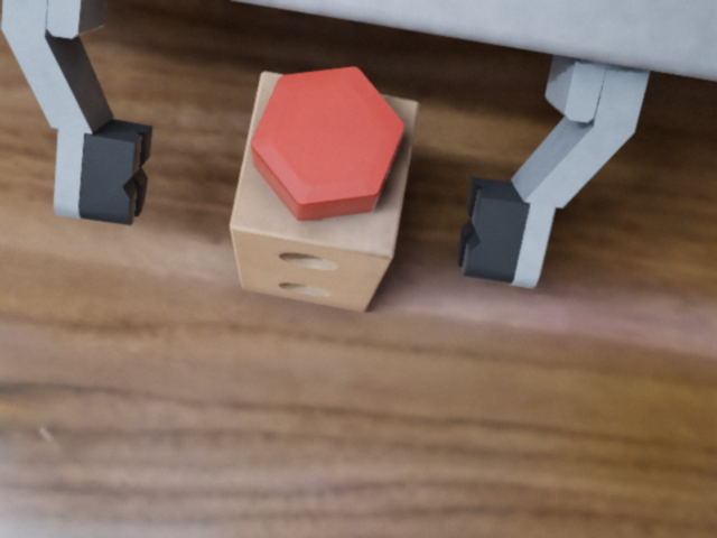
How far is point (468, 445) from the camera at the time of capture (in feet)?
0.768

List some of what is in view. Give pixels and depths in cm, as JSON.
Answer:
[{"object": "red hexagonal block", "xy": [319, 142], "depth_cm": 16.8}]

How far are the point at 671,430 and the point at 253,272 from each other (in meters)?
0.106

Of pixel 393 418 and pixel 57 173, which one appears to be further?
pixel 393 418

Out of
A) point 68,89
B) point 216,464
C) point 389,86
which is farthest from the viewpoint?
point 389,86

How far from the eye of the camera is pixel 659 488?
0.236 metres

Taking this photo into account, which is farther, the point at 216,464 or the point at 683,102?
the point at 683,102

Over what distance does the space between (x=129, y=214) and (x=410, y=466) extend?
0.087m

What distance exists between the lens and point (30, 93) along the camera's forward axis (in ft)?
0.793

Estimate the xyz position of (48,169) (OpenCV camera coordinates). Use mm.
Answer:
(-73, -23, 238)

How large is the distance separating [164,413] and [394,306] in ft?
0.192

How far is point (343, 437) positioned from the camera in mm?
232

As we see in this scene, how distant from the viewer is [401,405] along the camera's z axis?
235mm

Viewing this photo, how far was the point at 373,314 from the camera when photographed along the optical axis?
9.38 inches

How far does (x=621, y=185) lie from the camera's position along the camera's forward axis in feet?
0.819

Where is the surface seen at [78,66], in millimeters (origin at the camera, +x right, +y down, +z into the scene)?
(-54, -39, 195)

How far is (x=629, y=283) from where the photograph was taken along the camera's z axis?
245 millimetres

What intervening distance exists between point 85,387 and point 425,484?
0.264 ft
